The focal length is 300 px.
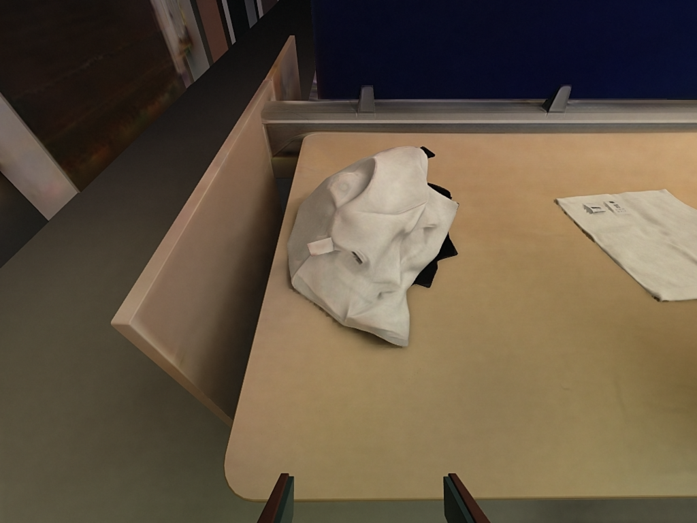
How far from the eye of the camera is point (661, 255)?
0.58 meters

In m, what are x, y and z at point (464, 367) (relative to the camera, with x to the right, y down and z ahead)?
(0.170, 0.155, 0.434)

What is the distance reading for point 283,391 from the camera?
1.348 feet

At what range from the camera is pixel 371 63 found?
32.76 inches

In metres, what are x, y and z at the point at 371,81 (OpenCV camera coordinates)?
(0.069, -0.528, 0.866)

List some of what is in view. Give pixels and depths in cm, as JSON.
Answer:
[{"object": "white towel", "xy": [653, 222], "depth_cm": 64.7}]

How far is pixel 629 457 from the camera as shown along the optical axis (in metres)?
0.36

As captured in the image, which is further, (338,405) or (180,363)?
(180,363)

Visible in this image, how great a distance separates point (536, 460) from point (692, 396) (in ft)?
0.85

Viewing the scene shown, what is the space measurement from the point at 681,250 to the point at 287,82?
1399 mm

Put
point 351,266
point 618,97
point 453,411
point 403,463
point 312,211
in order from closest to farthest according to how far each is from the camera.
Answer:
point 403,463
point 453,411
point 351,266
point 312,211
point 618,97

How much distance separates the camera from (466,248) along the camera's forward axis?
59.7 centimetres

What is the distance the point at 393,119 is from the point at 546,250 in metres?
0.59

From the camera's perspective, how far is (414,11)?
2.446ft

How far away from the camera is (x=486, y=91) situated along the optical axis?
888 millimetres

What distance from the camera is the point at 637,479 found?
345mm

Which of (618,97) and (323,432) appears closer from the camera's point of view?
(323,432)

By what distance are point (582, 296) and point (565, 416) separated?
0.751 feet
